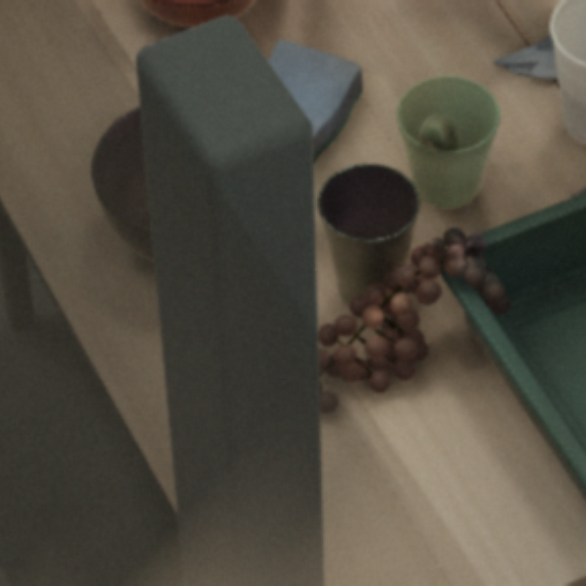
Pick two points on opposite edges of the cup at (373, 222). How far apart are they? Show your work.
Physical span ~ 8.6 cm
Edge pixels: (359, 165), (386, 276)
Span in the image = sqrt((386 - 359)**2 + (276 - 165)**2) = 114 px
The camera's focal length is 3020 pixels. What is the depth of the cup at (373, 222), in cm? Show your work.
Distance = focal length * physical span / span in the image = 3020 * 8.6 / 114 = 227.8 cm
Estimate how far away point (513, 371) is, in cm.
218.1
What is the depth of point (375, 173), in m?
2.261
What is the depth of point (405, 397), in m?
2.252
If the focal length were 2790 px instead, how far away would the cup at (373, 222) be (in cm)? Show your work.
Distance = focal length * physical span / span in the image = 2790 * 8.6 / 114 = 210.5 cm
